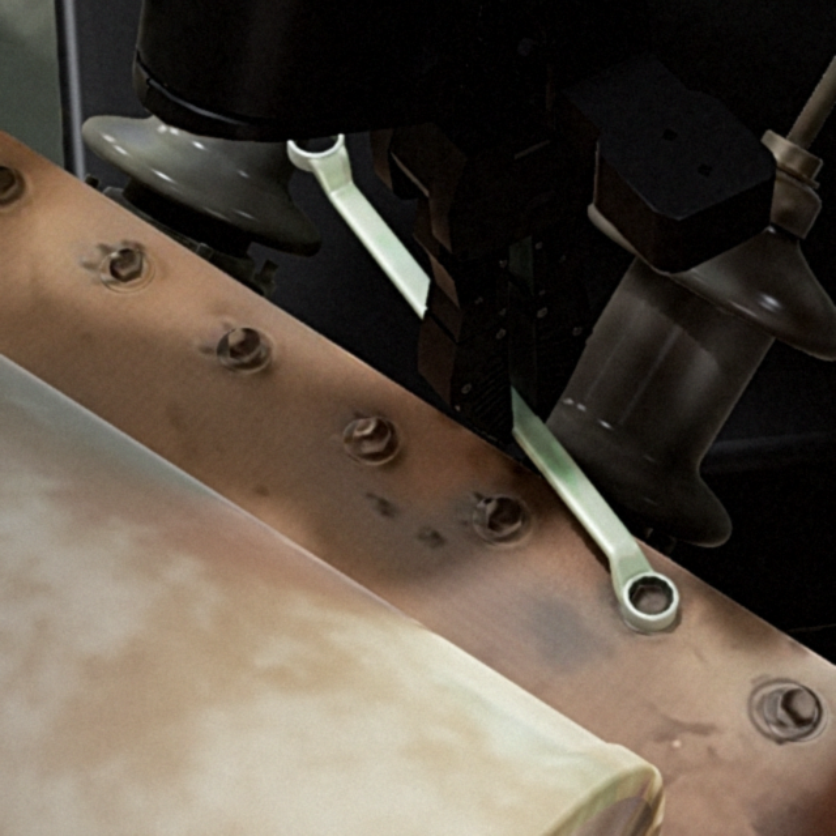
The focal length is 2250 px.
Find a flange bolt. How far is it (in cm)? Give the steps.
Pixel: (238, 344)
Endpoints: (244, 328), (244, 362)
Apparent span = 362 - 328 = 34 px
Actual span: about 1.6 cm
Distance = focal length * actual span / apparent span = 2250 * 1.6 / 34 = 105.9 cm
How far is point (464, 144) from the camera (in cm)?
79.9
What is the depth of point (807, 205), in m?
0.99
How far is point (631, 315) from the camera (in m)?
1.00
